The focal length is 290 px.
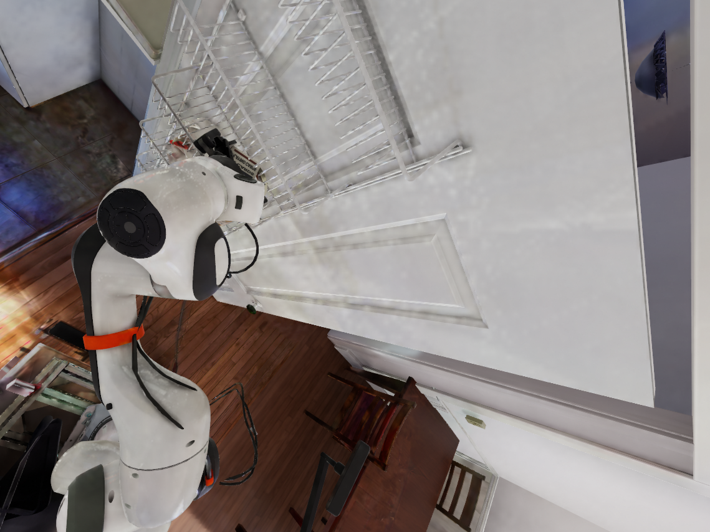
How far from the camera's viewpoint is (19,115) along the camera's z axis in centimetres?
135.9

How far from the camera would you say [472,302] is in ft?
1.613

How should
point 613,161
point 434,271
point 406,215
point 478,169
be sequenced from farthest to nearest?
point 434,271 → point 406,215 → point 478,169 → point 613,161

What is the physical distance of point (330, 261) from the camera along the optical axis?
69.1 centimetres

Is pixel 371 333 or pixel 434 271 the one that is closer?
pixel 434 271

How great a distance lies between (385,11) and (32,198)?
1937mm

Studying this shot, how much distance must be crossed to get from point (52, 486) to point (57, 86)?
1771mm

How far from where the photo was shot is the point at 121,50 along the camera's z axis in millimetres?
1275

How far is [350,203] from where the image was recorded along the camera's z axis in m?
0.522

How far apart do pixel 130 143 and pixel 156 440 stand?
1904 millimetres

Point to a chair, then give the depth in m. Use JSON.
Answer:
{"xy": [361, 420], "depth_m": 1.981}

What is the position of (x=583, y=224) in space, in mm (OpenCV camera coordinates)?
(245, -44, 314)

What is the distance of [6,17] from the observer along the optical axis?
3.114 feet

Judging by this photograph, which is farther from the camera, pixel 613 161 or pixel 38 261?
pixel 38 261

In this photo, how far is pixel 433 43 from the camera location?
0.990 feet

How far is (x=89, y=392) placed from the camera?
3.005ft

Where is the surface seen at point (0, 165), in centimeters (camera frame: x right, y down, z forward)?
(-165.7, -46.8, 131.4)

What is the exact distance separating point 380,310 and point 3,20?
1.570 metres
